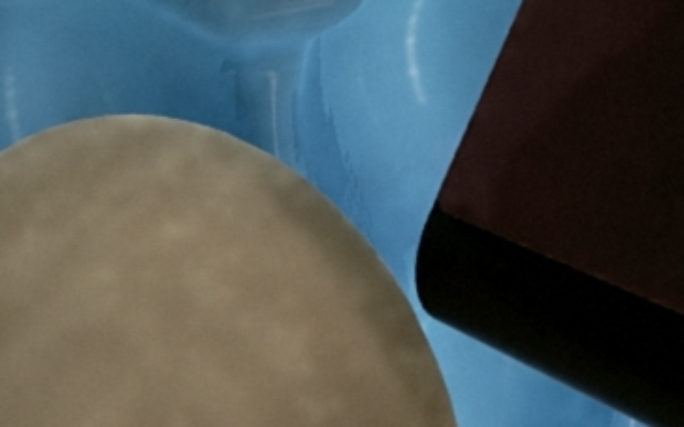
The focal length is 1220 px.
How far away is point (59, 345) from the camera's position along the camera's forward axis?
6.5cm

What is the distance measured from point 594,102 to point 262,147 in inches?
2.29

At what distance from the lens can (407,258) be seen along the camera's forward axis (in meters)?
0.144

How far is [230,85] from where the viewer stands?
129mm

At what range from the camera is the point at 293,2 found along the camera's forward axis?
0.112m

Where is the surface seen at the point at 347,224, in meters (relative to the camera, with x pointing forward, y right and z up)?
(0.081, 0.000, -0.001)

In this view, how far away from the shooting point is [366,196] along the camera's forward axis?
0.147 metres

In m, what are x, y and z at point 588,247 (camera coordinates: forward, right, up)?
(0.077, 0.015, -0.002)

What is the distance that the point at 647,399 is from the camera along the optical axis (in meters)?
0.077

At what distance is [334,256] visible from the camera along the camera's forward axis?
75 mm

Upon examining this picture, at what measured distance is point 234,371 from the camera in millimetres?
65

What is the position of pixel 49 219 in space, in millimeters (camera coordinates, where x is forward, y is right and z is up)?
(71, -17, 0)

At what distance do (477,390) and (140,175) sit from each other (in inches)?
4.49

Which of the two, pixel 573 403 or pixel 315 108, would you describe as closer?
pixel 315 108

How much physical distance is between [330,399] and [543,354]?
0.070 feet

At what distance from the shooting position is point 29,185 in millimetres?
74

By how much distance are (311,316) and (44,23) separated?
7.9cm
